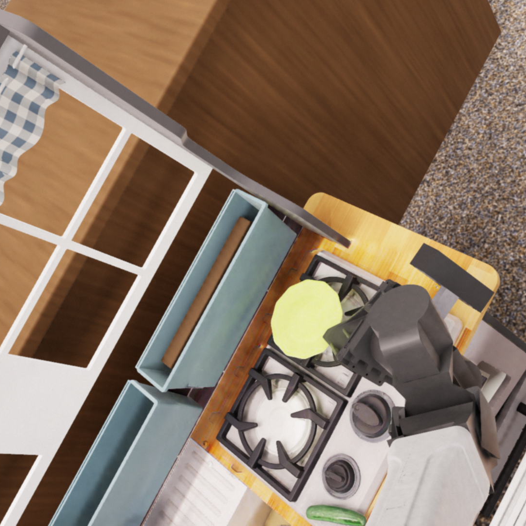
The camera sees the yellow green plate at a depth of 793 millimeters.
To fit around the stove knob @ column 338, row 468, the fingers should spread 35 millimeters.
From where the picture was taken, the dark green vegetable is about 736 millimeters away.
